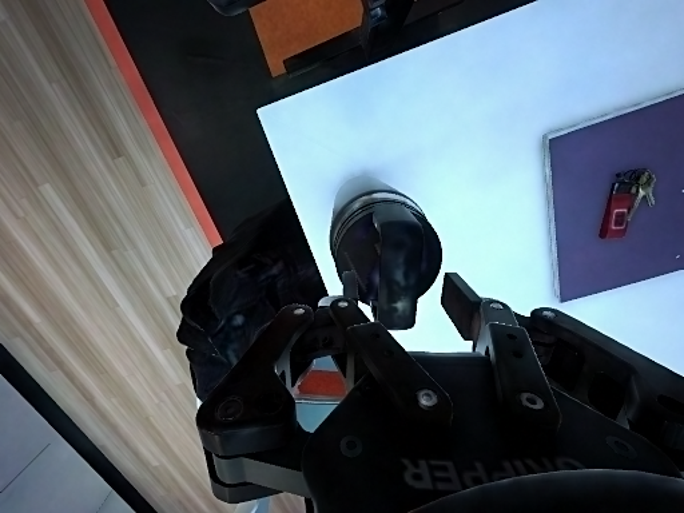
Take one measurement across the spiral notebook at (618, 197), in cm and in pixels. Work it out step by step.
Real span ≈ 27.0 cm
Endpoints: (612, 112), (626, 285)
Span in pixels = √((626 − 612)² + (285 − 112)²) = 174 px
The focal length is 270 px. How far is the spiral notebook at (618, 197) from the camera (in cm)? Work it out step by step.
Distance = focal length × real span ÷ span in pixels = 270 × 27.0 ÷ 174 = 41.9 cm
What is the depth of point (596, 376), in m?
0.09
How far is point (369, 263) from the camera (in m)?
0.18
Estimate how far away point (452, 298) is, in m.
0.15
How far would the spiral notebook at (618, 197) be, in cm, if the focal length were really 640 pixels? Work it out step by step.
Distance = focal length × real span ÷ span in pixels = 640 × 27.0 ÷ 174 = 99.3 cm
